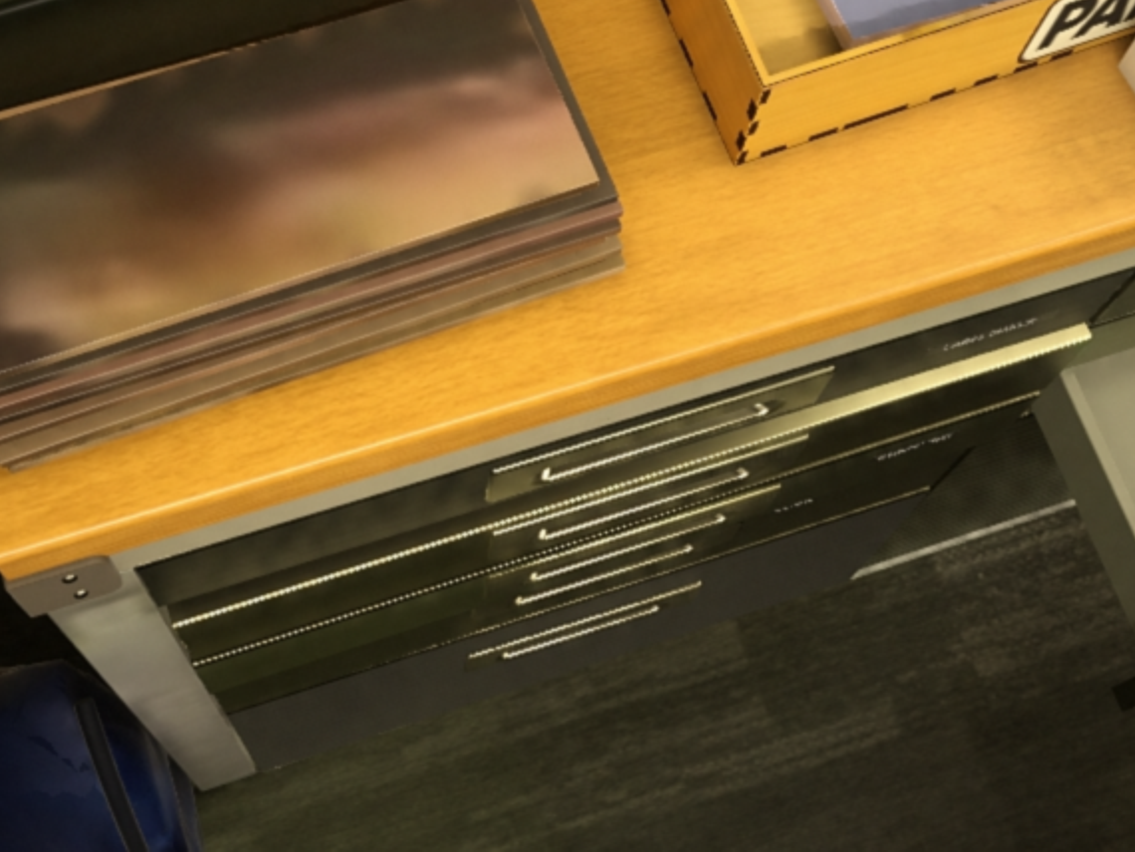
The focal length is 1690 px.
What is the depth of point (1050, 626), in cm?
180.6
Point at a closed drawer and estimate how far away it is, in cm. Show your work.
Location: (783, 387)
Edge pixels: (145, 587), (1108, 297)
Size in the image = √((1108 - 145)² + (587 - 297)²) = 1006 px
Actual size ≈ 57.7 cm
Distance from the camera = focal length × actual size / size in the image = 1690 × 57.7 / 1006 = 96.9 cm
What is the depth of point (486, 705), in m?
1.735
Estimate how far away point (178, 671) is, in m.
1.085
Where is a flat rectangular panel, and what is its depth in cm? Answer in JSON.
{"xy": [22, 413], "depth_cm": 75.9}
